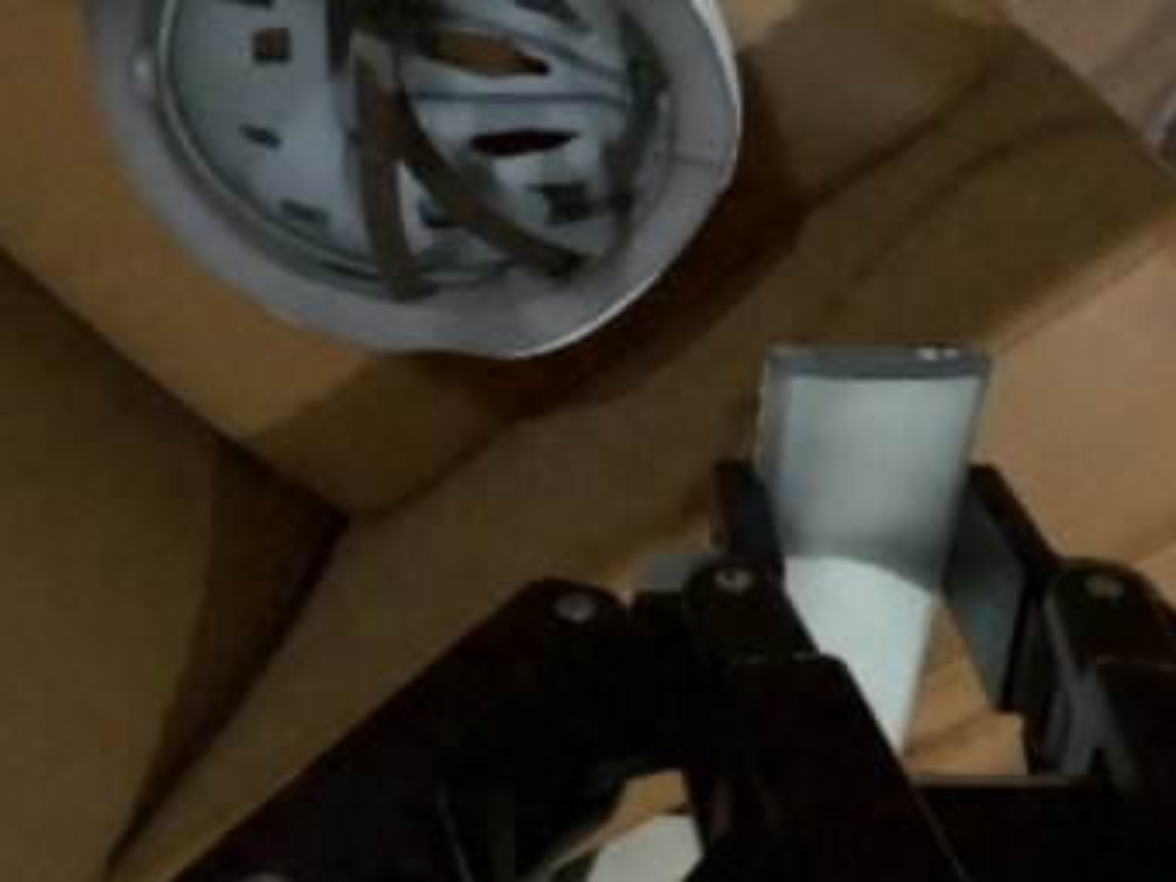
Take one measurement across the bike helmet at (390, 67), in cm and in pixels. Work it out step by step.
Physical size ≈ 24.3 cm
Edges: (90, 67), (735, 67)
Size in the image = 735 - 90 = 645 px
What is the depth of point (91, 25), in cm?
39.6
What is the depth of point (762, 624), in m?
0.115
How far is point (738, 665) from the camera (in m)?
0.101
